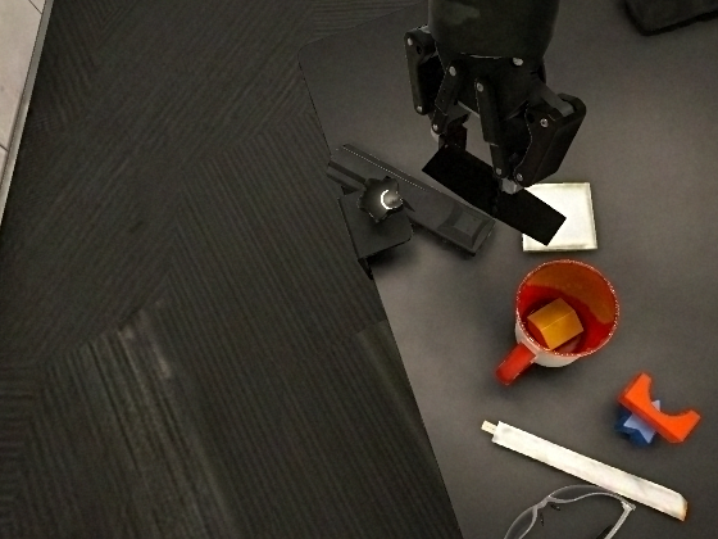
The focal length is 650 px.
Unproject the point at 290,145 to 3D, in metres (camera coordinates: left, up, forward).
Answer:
(0.186, 0.336, 1.774)

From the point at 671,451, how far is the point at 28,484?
1.49 meters

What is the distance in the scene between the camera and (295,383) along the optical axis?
1569 millimetres

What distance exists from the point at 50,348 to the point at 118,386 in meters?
0.22

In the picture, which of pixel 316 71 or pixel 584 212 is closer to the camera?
pixel 584 212

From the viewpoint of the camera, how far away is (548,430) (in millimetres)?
659

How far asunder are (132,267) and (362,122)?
1121mm

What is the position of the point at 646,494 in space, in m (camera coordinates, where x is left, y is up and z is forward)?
(-0.275, -0.215, 0.619)

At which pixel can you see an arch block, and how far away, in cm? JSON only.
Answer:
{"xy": [681, 429], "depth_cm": 57.6}

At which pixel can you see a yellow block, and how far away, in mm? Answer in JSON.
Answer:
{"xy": [555, 320], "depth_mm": 642}

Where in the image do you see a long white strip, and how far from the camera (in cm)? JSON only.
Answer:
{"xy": [544, 452], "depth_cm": 64.6}

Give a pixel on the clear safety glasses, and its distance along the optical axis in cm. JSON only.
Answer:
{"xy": [516, 529], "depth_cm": 61.0}

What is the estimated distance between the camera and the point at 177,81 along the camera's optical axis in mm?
1893

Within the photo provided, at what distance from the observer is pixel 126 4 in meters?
2.01

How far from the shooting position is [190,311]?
1665 millimetres

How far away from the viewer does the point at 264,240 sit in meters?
1.70

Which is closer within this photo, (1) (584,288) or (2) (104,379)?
(1) (584,288)

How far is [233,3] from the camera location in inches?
76.87

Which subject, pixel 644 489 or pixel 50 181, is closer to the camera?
pixel 644 489

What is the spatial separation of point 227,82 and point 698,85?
1.40 metres

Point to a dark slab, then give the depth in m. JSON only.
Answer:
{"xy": [462, 229], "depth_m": 0.709}

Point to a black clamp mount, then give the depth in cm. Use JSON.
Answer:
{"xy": [368, 227], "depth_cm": 70.5}

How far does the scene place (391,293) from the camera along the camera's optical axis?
72.6 centimetres
